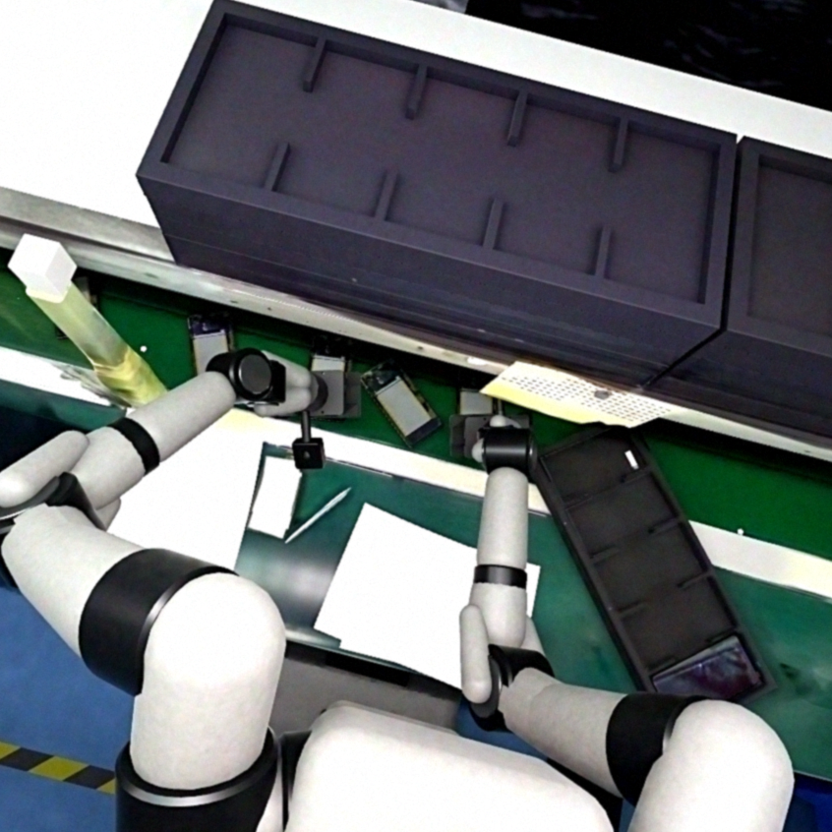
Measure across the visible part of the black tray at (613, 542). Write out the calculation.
Actual size ≈ 20.8 cm
Opposite edges: (594, 603), (702, 545)
Size in the image = √((702 − 594)² + (603 − 545)²) = 123 px
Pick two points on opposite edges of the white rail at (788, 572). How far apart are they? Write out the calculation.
Actual size ≈ 6.7 cm
Opposite edges: (785, 586), (795, 549)
Size in the image = √((795 − 785)² + (586 − 549)²) = 38 px
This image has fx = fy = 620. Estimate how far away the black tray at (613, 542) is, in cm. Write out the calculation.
Distance = focal length × actual size ÷ size in the image = 620 × 20.8 ÷ 123 = 104.8 cm
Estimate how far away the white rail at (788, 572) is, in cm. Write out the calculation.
Distance = focal length × actual size ÷ size in the image = 620 × 6.7 ÷ 38 = 109.3 cm
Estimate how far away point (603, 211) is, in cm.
53.7
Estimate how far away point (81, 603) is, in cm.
38.0
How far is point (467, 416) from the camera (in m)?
0.967
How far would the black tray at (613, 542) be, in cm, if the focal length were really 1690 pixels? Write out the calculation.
Distance = focal length × actual size ÷ size in the image = 1690 × 20.8 ÷ 123 = 285.8 cm
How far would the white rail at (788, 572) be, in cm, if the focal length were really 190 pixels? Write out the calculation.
Distance = focal length × actual size ÷ size in the image = 190 × 6.7 ÷ 38 = 33.5 cm
